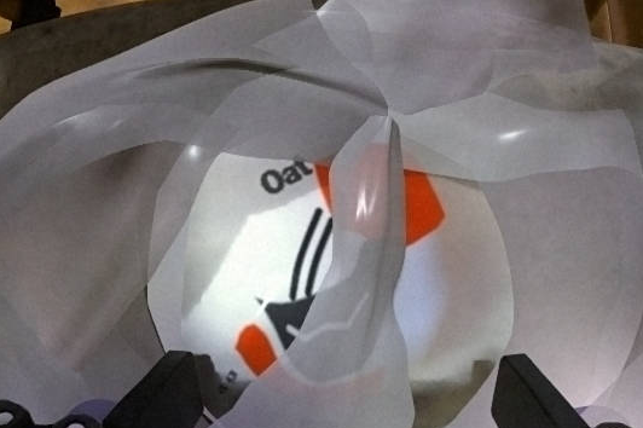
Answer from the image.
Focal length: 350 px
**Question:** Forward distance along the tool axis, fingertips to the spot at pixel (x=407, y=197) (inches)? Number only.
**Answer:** 0.4

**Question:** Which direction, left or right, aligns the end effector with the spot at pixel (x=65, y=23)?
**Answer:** left

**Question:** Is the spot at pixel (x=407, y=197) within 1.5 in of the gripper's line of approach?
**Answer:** No

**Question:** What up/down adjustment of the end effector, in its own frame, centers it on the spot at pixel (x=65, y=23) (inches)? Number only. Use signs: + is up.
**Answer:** +5.3

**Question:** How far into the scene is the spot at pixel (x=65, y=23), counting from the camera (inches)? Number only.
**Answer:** 4.8

